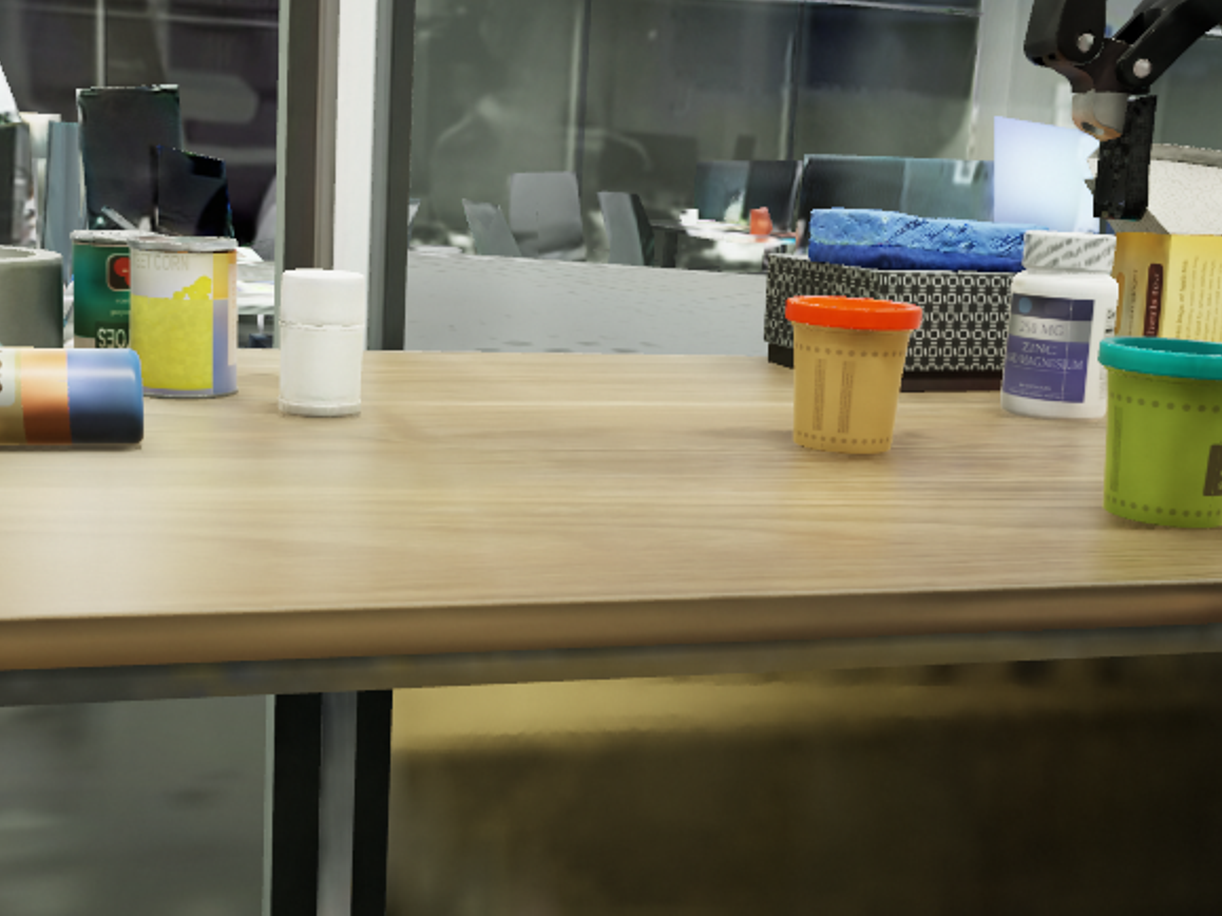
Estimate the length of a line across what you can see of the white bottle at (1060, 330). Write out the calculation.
Physical span ≈ 6.6 cm
Edges: (1051, 419), (1066, 272)
Apparent span = √((1066 − 1051)² + (419 − 272)²) = 148 px
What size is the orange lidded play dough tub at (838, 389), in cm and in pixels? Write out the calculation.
Physical span ≈ 4.8 cm
Edges: (843, 453), (852, 329)
Apparent span = √((852 − 843)² + (453 − 329)²) = 124 px
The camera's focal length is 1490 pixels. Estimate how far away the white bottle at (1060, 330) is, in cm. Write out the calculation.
Depth = focal length × physical span ÷ apparent span = 1490 × 6.6 ÷ 148 = 66.4 cm
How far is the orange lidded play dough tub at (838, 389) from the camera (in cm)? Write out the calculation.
Depth = focal length × physical span ÷ apparent span = 1490 × 4.8 ÷ 124 = 57.7 cm
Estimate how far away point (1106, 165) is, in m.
0.46
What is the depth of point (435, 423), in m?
0.59
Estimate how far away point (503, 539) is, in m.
0.42
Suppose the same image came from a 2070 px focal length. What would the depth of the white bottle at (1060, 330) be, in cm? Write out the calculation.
Depth = focal length × physical span ÷ apparent span = 2070 × 6.6 ÷ 148 = 92.3 cm
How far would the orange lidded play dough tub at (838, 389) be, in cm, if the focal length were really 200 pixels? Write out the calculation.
Depth = focal length × physical span ÷ apparent span = 200 × 4.8 ÷ 124 = 7.7 cm
